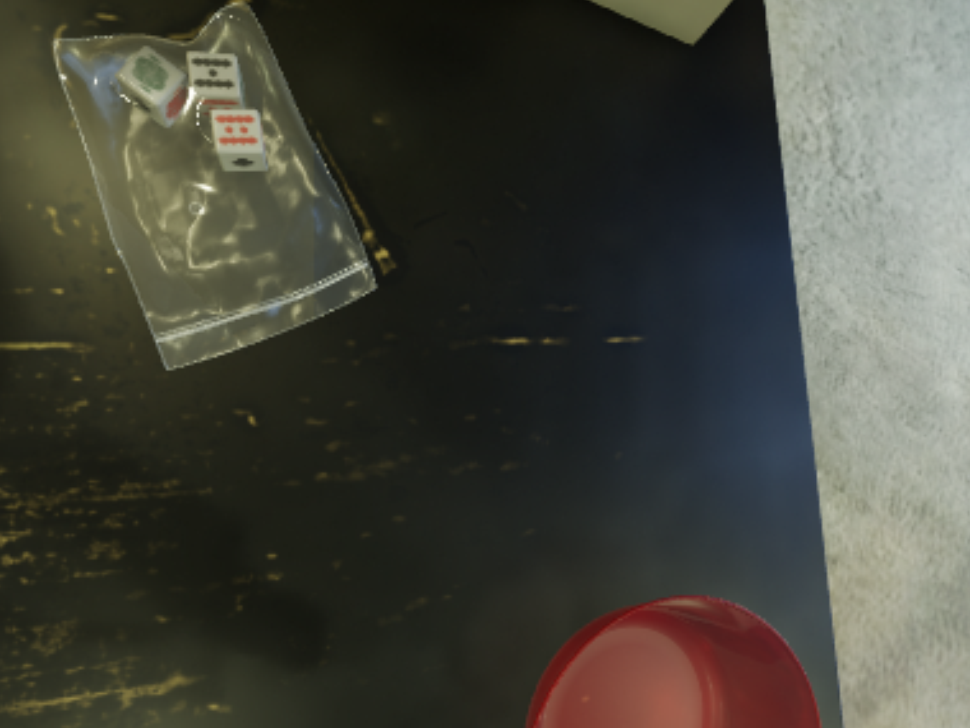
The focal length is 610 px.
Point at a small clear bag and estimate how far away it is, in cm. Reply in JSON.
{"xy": [228, 159], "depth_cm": 20.9}
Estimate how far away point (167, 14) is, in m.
0.225
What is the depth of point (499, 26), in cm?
26.7
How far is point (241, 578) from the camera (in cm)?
21.4
